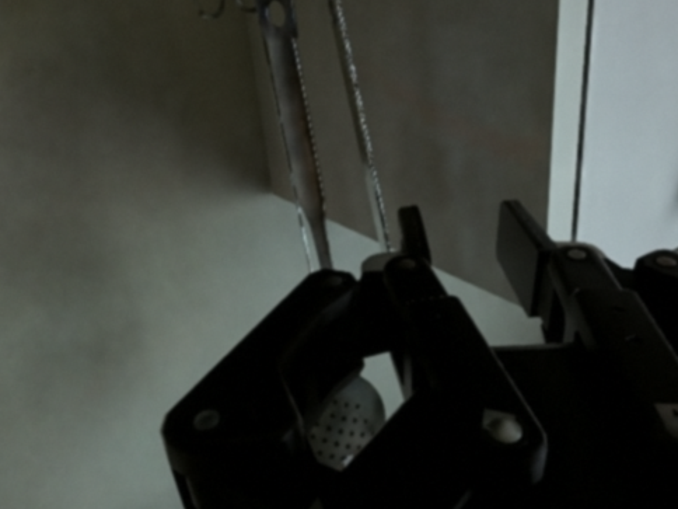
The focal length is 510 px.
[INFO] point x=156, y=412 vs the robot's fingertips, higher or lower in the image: lower
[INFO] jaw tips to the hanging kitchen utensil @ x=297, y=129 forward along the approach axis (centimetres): 10.8
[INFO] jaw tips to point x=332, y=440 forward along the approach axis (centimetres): 9.7
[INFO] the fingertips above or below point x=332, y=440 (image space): above
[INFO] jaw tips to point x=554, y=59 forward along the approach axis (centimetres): 6.8
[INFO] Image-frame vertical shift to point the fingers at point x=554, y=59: up
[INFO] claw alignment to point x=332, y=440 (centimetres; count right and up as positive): (-4.6, -20.5)
